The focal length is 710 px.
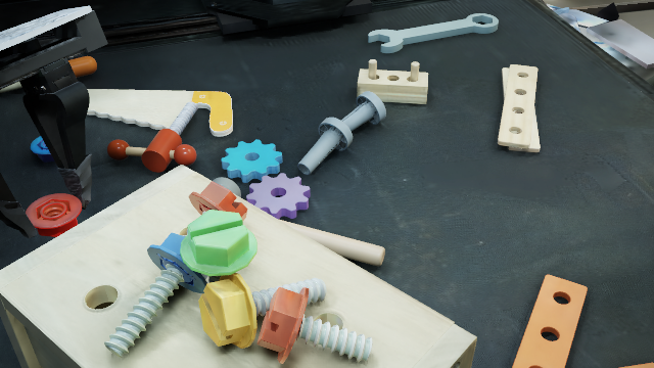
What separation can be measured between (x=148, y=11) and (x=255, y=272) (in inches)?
25.38

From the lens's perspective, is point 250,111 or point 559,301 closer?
point 559,301

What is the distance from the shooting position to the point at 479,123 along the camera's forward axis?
0.690 m

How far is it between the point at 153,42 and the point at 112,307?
1.842 ft

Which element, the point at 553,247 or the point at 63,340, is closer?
the point at 63,340

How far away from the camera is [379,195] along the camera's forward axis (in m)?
0.602

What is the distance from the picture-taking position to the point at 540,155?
0.646m

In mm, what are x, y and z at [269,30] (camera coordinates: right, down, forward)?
(-70, -187, 858)

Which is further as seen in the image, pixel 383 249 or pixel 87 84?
pixel 87 84

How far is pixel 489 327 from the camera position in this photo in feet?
1.596

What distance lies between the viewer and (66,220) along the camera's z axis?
44.4 cm

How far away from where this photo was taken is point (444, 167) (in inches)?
24.94

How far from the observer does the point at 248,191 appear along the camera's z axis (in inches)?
23.94

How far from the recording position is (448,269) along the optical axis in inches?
20.92

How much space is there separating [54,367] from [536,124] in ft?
1.603

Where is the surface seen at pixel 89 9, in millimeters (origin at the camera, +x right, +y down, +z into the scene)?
(-149, -109, 442)

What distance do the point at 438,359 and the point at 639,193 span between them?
1.216ft
